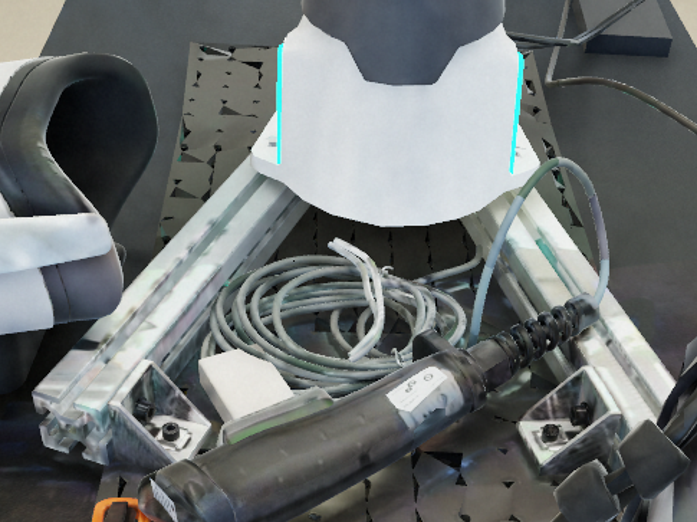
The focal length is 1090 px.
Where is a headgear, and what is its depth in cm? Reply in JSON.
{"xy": [12, 223], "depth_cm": 50.4}
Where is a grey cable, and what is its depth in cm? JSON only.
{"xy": [523, 190], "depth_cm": 56.1}
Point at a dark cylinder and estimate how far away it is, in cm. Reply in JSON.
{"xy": [269, 445], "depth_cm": 51.8}
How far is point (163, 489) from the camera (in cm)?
51.1
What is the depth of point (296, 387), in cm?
62.5
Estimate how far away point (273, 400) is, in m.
0.588
